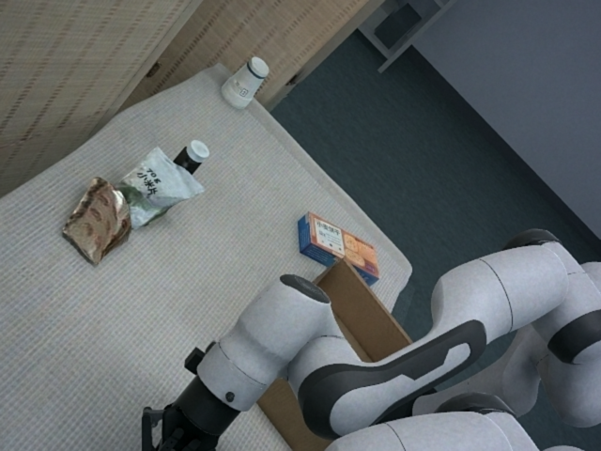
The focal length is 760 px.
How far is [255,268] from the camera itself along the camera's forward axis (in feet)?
5.07

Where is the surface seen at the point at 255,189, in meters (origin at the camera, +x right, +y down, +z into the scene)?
(-0.100, -0.081, 1.695)

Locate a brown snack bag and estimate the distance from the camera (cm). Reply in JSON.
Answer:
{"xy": [106, 227], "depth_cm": 129.7}

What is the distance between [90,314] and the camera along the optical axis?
1.22 metres

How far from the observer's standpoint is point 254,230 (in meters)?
1.61

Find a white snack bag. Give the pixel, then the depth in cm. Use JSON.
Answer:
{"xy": [161, 178], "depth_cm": 135.5}

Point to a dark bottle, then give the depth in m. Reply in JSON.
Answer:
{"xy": [187, 161], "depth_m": 1.357}

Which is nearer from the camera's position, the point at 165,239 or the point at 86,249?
the point at 86,249

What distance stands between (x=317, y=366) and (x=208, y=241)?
0.62 m

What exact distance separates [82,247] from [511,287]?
0.70 m

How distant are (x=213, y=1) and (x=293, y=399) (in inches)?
42.01

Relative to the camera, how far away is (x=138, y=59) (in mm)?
1468

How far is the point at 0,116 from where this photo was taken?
4.532ft

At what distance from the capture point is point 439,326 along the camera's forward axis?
37.88 inches

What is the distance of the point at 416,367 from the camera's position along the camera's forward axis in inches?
36.52

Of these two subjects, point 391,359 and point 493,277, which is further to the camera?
point 493,277

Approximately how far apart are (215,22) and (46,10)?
2.516ft

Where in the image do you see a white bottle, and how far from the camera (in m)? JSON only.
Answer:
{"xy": [237, 87], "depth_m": 1.791}

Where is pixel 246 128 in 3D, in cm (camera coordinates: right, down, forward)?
(-12.9, -23.2, 180.7)

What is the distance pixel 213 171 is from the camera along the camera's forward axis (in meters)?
1.63

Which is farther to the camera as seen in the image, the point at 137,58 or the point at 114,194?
the point at 137,58
